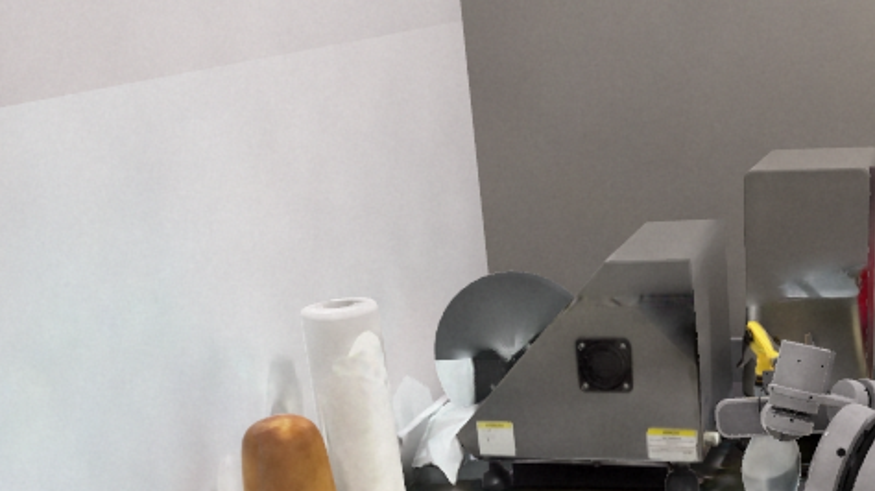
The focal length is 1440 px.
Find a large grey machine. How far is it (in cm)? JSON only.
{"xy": [599, 377], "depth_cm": 216.3}
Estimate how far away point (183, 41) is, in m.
1.773
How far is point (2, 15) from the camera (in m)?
1.452
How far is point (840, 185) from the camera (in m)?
2.059
